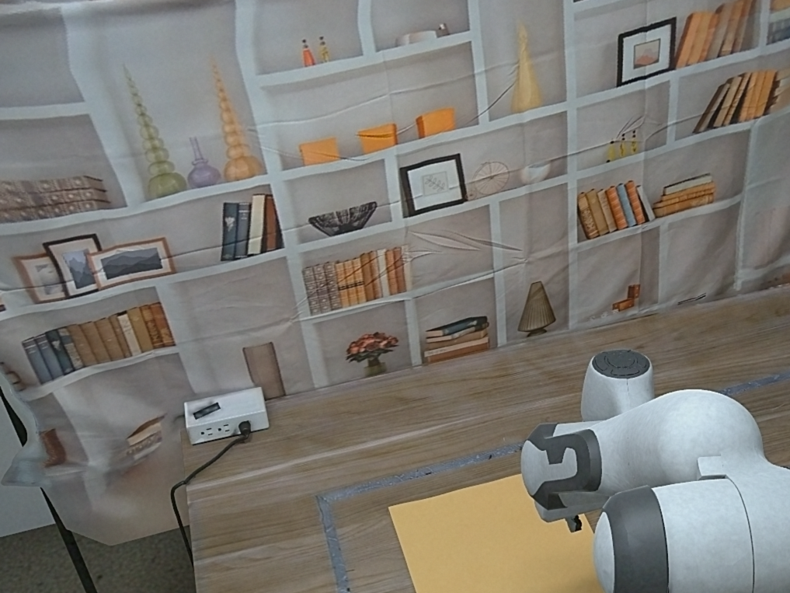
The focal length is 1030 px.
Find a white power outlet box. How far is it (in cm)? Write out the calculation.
Location: (224, 418)
Opposite edges: (185, 424), (265, 408)
Apparent size = √((265 − 185)² + (424 − 408)²) = 82 px
True size ≈ 14.0 cm
Distance = focal length × true size / apparent size = 1030 × 14.0 / 82 = 175.9 cm
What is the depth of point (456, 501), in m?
1.732
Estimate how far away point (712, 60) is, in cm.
183.6
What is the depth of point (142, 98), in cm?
147.8
